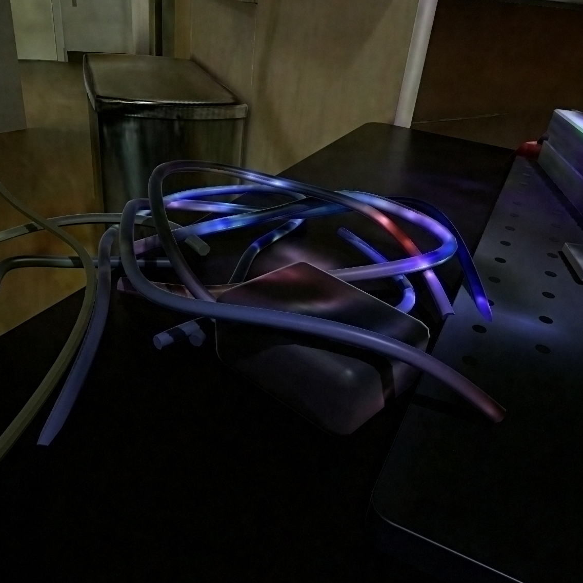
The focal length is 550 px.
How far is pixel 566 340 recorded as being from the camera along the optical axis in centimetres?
23.3

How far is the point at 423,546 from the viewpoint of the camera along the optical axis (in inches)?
5.71

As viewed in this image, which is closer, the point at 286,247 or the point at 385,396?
the point at 385,396

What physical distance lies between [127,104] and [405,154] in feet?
1.902

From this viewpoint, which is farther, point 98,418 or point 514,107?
point 514,107

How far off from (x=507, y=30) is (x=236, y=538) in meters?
1.219

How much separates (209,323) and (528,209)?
24.9cm

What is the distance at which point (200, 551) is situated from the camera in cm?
14.7

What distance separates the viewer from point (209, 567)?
0.471 ft

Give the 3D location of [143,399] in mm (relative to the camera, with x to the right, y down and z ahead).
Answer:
(-52, 38, 194)

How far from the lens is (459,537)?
14.5 centimetres

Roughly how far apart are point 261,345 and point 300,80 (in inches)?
26.79

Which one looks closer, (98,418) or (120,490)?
(120,490)

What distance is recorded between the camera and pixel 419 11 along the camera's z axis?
539 millimetres

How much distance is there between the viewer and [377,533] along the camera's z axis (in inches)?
5.96

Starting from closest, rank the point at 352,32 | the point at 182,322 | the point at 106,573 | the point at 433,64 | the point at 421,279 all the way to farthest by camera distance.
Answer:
1. the point at 106,573
2. the point at 182,322
3. the point at 421,279
4. the point at 352,32
5. the point at 433,64

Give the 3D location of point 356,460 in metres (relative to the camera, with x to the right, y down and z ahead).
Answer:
(0.021, 0.055, 0.181)

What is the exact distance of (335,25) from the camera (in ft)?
2.239

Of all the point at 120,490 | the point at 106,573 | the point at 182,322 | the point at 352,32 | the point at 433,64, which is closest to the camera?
the point at 106,573

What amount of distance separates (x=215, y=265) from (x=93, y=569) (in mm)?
166

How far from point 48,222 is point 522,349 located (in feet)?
0.721

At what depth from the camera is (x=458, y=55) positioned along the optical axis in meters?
1.098

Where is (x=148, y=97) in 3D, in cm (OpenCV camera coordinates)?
(-24.4, -33.2, 93.4)
